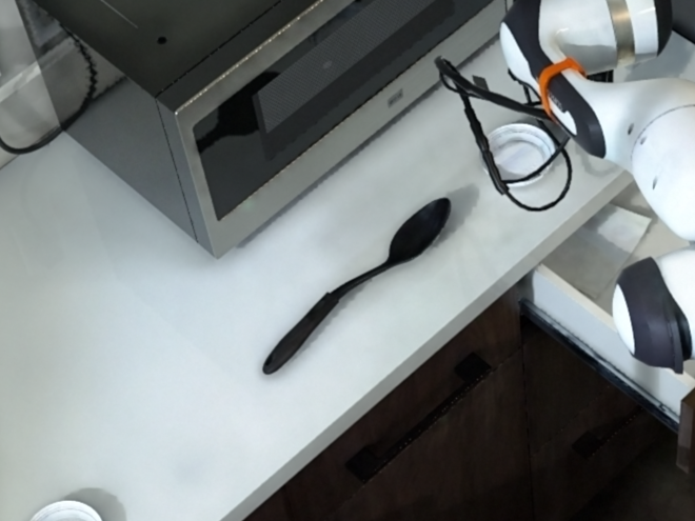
<question>What's the camera's distance to the drawer located at (591, 464)? (Unit: m) No need to be exact. Format: JSON</question>
<answer>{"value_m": 2.8}</answer>
<question>Tell me whether point (693, 157) is closer to the camera than the small round dish located at (67, 518). Format: JSON</question>
<answer>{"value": true}</answer>
<question>what depth is point (396, 501) at
(Unit: m) No need to be exact. Format: JSON</question>
<answer>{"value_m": 2.4}</answer>
